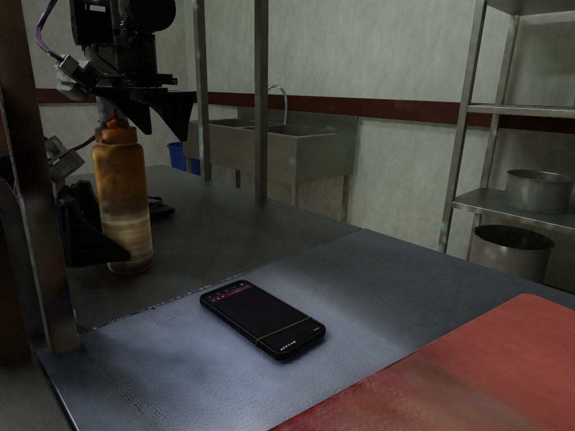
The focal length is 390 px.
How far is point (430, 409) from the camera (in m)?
0.335
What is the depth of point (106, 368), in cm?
40.2
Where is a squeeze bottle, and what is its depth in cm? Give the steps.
Location: (122, 219)
Endpoints: (117, 144), (129, 273)
Span in pixels = sqrt((129 - 117)**2 + (273 - 144)**2) = 130 px
Real span ~ 19.8 cm
Distance = focal length * real span / span in pixels = 390 * 19.8 / 130 = 59.4 cm
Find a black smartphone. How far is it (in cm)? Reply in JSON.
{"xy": [287, 338], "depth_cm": 44.1}
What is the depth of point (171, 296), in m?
0.548
